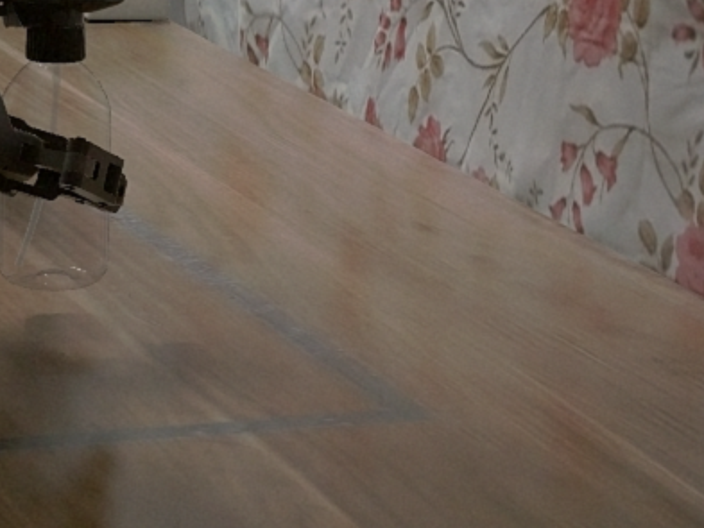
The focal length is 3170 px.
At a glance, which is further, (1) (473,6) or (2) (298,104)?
(2) (298,104)

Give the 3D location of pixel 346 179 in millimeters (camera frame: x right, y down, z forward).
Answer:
(-4, -56, 2087)

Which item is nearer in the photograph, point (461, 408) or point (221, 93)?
point (461, 408)

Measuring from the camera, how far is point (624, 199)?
1.92 meters

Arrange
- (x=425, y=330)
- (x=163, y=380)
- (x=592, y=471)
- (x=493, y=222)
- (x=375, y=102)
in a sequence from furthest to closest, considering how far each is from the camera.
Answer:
(x=375, y=102) > (x=493, y=222) > (x=425, y=330) > (x=163, y=380) > (x=592, y=471)

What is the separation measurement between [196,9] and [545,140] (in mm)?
739

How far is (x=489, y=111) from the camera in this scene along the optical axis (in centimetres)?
209.8

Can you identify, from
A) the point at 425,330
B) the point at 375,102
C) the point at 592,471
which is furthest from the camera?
the point at 375,102

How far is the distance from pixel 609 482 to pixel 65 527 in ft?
0.87

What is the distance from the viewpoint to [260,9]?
2474mm

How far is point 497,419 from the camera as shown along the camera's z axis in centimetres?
157.1

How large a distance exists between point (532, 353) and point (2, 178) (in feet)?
0.98

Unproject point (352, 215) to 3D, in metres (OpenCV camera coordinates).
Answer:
(0.000, -0.030, 1.987)

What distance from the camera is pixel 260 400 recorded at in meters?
1.59

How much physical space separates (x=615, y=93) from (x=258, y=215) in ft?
0.77

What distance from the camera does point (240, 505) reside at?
1.42m

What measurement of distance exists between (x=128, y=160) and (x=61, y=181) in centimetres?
52.7

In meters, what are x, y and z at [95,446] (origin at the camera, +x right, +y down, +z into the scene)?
(-0.122, 0.087, 1.500)

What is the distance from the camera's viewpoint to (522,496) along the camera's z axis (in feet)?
4.77

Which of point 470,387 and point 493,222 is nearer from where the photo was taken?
point 470,387

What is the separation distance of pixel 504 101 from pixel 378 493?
0.67 metres

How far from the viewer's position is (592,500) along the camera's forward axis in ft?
4.77

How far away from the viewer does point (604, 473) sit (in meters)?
1.49
